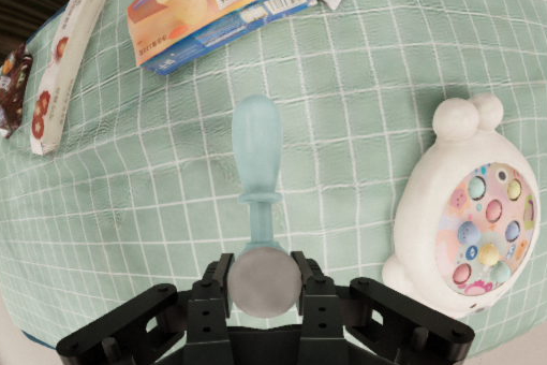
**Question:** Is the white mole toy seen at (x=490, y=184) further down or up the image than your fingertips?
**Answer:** up

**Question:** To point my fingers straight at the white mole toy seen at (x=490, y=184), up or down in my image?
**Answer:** up

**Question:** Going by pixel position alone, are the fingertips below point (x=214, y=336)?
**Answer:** no

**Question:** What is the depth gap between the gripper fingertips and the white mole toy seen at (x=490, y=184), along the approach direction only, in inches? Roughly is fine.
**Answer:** 2 inches

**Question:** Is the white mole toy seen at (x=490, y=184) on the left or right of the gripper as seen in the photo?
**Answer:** right

